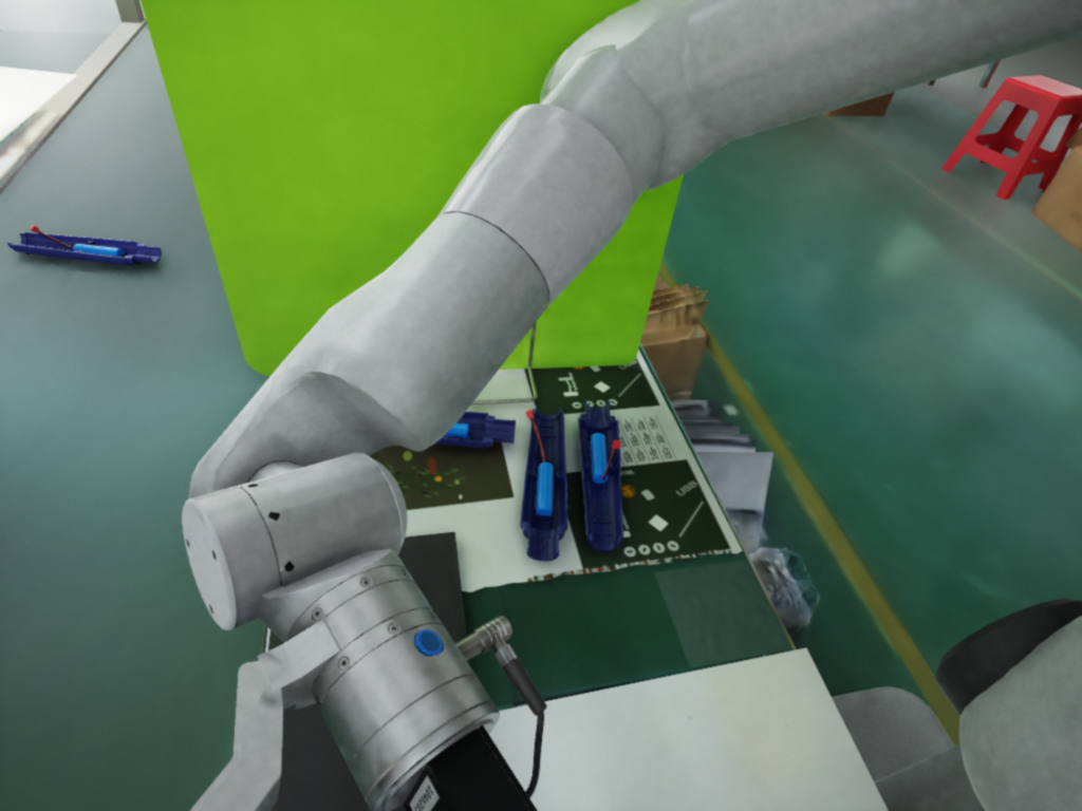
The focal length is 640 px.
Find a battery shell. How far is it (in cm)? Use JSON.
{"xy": [538, 500], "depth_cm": 54.4}
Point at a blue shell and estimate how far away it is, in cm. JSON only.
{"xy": [36, 242], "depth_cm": 78.1}
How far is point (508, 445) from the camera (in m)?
0.61
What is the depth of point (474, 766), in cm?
23.1
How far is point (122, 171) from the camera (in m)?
0.95
